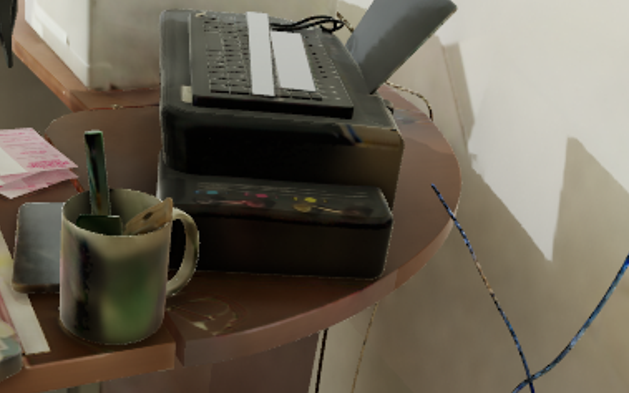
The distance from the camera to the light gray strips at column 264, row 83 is 0.85 metres.
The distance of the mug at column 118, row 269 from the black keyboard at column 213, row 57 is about 0.34 metres.
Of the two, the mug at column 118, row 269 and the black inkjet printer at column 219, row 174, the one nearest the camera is the mug.
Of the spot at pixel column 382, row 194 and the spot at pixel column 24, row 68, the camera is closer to the spot at pixel column 382, row 194.
